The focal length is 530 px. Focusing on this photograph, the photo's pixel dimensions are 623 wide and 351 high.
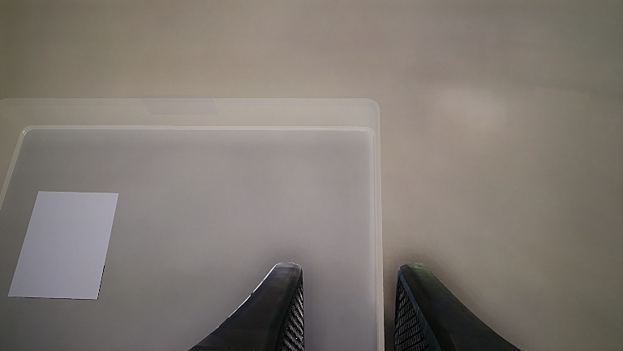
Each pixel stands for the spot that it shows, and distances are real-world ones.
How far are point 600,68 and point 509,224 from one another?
0.06 meters

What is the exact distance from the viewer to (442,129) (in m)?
0.16

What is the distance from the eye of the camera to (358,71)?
0.551 feet

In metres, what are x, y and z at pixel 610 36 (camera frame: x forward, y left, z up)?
(0.169, -0.095, 0.044)

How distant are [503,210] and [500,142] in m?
0.02

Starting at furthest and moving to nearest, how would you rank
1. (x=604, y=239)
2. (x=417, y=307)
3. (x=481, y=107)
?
(x=481, y=107) → (x=604, y=239) → (x=417, y=307)

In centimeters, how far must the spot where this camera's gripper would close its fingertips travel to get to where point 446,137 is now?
5.9

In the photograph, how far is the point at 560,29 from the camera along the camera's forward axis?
0.17 meters

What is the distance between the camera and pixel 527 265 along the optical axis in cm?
13.8

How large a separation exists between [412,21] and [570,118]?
58mm

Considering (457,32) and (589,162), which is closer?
(589,162)

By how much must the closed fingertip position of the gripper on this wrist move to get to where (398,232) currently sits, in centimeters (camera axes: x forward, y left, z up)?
(1.8, -1.4, 1.4)

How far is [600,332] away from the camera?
0.13 meters

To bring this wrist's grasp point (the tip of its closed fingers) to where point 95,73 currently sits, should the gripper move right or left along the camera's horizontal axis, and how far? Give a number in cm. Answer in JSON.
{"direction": "left", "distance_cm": 8.0}

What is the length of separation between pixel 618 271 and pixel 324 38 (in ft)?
0.36

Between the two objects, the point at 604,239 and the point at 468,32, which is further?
the point at 468,32

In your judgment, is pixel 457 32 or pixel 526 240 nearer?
pixel 526 240

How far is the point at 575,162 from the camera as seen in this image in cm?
15.0

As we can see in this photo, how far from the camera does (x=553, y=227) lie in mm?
142

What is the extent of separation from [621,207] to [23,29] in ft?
0.65

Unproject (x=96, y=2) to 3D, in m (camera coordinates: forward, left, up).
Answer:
(0.188, 0.076, 0.061)

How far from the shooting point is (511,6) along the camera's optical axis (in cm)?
17.6

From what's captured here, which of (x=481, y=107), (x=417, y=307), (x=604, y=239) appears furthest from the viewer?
(x=481, y=107)

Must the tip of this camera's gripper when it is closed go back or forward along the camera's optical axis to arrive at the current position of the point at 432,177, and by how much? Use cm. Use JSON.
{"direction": "forward", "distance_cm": 2.5}

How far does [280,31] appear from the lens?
0.582 ft

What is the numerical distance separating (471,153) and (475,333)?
75 millimetres

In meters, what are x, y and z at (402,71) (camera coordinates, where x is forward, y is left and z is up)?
(0.167, -0.029, 0.032)
